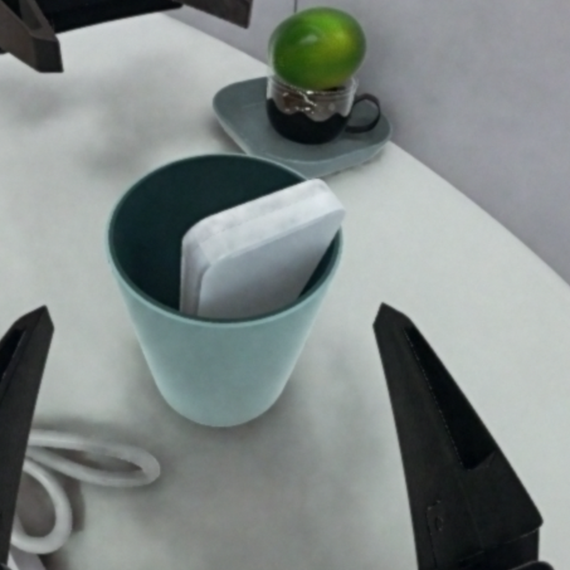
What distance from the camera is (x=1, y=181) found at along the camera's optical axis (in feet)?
0.870

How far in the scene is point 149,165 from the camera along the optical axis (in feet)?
0.964

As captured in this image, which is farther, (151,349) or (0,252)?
(0,252)

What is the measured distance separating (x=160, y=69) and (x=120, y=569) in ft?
1.465

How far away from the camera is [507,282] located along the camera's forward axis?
26.6 cm

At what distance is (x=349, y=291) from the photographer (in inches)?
9.68

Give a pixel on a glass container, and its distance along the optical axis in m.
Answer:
(327,108), 0.292 m

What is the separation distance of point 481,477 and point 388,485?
4.83 inches

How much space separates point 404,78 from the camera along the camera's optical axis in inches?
12.05

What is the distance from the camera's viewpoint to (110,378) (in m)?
0.193

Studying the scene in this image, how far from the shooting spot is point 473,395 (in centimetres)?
21.3

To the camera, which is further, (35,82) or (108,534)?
(35,82)

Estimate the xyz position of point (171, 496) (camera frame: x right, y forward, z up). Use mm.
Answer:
(-46, 165, -95)

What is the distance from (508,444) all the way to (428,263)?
12.6cm

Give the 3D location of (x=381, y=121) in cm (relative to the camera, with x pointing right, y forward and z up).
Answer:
(8.7, 33.4, 13.7)

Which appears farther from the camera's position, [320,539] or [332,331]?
[332,331]

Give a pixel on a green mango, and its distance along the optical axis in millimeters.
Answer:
(293, 49), 252 millimeters

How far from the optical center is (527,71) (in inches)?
8.77

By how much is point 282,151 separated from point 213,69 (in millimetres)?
171
